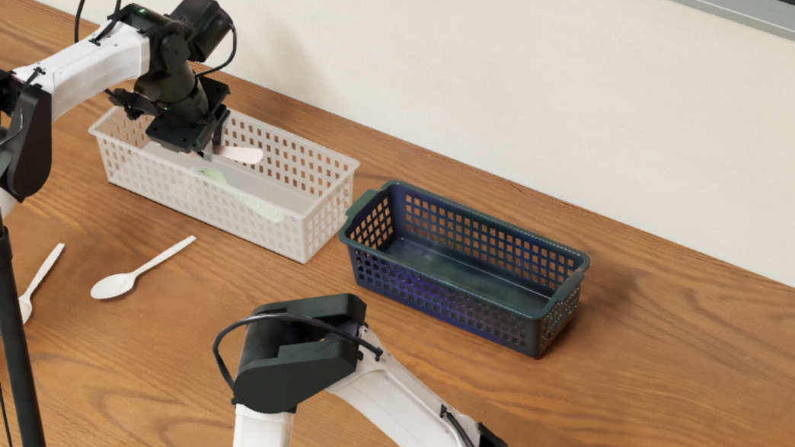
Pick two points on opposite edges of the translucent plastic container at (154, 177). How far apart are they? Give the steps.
True size ≈ 14.7 cm
Edge pixels: (198, 220), (242, 113)
Size in pixels = √((242 - 198)² + (220 - 113)²) = 116 px
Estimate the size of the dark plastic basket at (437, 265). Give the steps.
True size ≈ 30.0 cm
Edge pixels: (346, 220), (576, 312)
Size in pixels = √((576 - 346)² + (312 - 220)²) = 248 px
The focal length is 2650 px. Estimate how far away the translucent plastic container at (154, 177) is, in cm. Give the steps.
Depth = focal length × true size / size in pixels = 2650 × 14.7 / 116 = 335.8 cm
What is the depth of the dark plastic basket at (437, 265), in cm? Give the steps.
Depth = focal length × true size / size in pixels = 2650 × 30.0 / 248 = 320.6 cm
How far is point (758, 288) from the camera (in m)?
3.236
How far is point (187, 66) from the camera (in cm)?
321.5
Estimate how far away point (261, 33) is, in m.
3.490
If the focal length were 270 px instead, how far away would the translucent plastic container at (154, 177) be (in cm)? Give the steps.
Depth = focal length × true size / size in pixels = 270 × 14.7 / 116 = 34.2 cm
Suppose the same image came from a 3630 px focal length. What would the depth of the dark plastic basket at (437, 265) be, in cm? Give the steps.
Depth = focal length × true size / size in pixels = 3630 × 30.0 / 248 = 439.1 cm
